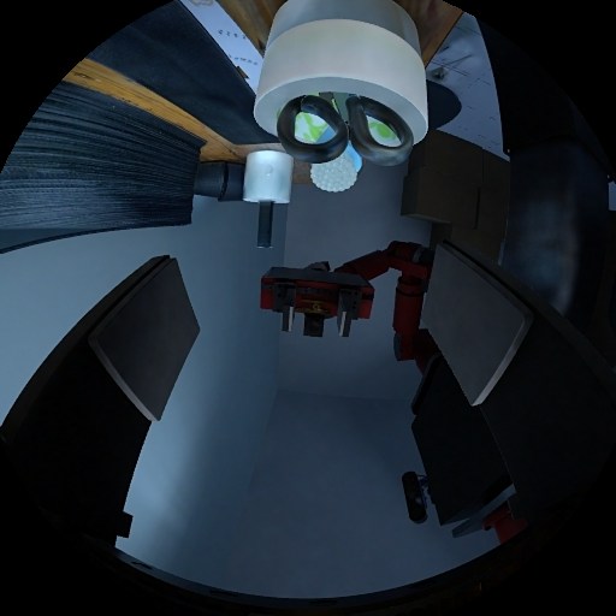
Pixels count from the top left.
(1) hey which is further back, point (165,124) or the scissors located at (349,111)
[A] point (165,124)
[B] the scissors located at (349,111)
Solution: A
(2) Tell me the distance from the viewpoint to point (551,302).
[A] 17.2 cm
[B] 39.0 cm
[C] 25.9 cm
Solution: A
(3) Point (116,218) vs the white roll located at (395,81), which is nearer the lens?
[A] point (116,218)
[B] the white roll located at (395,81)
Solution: B
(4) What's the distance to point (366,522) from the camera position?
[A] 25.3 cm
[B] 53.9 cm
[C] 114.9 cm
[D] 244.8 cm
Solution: C
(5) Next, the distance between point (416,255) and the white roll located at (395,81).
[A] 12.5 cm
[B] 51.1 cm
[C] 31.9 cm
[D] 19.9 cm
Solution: B
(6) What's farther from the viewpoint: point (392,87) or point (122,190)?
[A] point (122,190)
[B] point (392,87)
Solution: A
